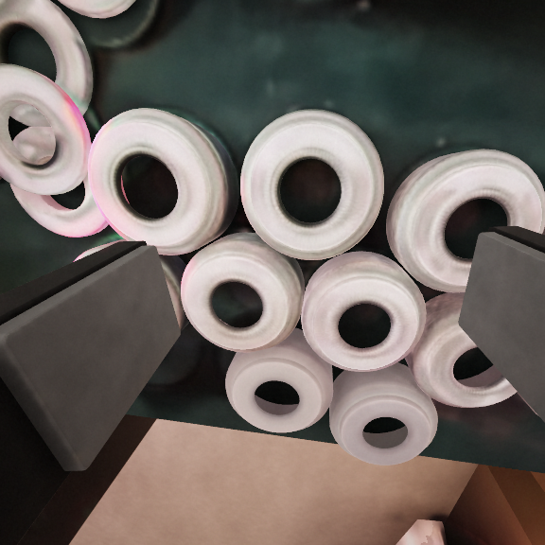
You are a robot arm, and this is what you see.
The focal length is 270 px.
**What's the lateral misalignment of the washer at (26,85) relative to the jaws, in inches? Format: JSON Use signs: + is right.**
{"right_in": -5.3}

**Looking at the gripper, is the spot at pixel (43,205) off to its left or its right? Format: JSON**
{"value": "left"}

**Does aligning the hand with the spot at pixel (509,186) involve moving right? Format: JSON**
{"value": true}

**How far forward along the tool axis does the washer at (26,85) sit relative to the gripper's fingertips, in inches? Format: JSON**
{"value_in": 3.5}

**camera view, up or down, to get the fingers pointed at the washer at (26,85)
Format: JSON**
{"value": "up"}

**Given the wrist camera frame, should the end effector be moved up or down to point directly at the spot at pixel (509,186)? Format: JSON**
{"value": "up"}

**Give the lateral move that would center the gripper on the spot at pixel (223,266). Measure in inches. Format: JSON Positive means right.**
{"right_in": -1.7}

